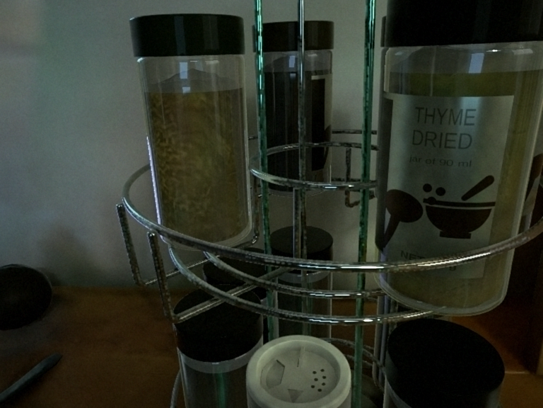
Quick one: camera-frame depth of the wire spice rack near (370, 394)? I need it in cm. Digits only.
26.5
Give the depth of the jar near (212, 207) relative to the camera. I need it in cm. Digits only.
16.1
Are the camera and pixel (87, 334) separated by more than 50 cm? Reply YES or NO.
NO.
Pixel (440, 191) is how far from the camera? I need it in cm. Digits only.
10.8
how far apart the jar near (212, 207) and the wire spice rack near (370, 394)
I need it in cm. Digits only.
18.6
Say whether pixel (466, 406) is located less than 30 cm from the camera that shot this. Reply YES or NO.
YES.
